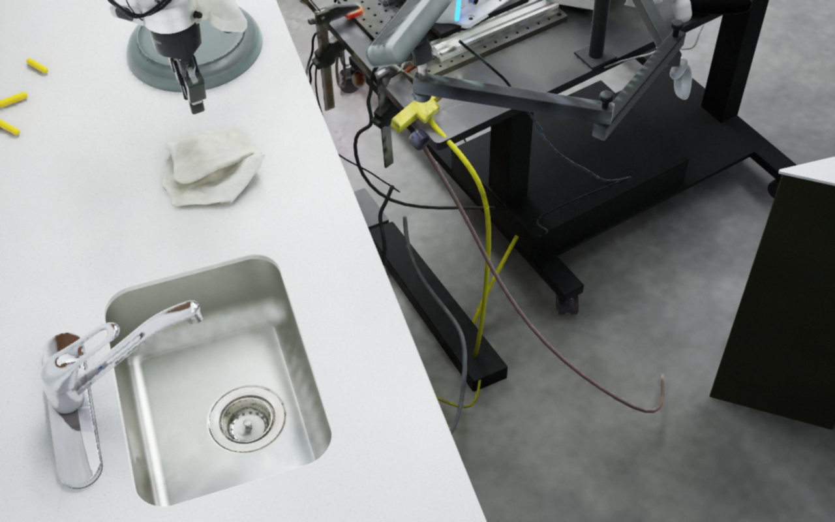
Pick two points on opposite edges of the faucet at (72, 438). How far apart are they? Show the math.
Actual span ≈ 5.9 cm
Edge pixels: (52, 442), (98, 435)
Span in pixels = √((98 − 52)² + (442 − 435)²) = 47 px
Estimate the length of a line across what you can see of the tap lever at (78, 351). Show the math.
Actual span ≈ 12.3 cm
Edge pixels: (44, 392), (102, 324)
Span in pixels = √((102 − 44)² + (392 − 324)²) = 89 px
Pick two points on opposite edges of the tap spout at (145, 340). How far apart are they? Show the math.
Actual span ≈ 24.7 cm
Edge pixels: (52, 406), (198, 303)
Span in pixels = √((198 − 52)² + (406 − 303)²) = 179 px
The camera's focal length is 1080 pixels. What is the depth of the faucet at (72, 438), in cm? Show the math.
Distance = focal length × actual span ÷ span in pixels = 1080 × 5.9 ÷ 47 = 135.6 cm
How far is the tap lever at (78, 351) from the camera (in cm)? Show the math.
Distance = focal length × actual span ÷ span in pixels = 1080 × 12.3 ÷ 89 = 149.3 cm
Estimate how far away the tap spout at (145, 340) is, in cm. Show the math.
Distance = focal length × actual span ÷ span in pixels = 1080 × 24.7 ÷ 179 = 149.0 cm
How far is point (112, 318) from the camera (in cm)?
166.1
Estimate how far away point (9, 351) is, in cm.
155.9
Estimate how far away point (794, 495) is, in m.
2.319
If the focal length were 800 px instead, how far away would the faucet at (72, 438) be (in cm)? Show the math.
Distance = focal length × actual span ÷ span in pixels = 800 × 5.9 ÷ 47 = 100.4 cm
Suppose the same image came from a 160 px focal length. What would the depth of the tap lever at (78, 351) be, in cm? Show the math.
Distance = focal length × actual span ÷ span in pixels = 160 × 12.3 ÷ 89 = 22.1 cm
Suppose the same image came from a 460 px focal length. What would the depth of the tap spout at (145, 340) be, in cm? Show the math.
Distance = focal length × actual span ÷ span in pixels = 460 × 24.7 ÷ 179 = 63.5 cm
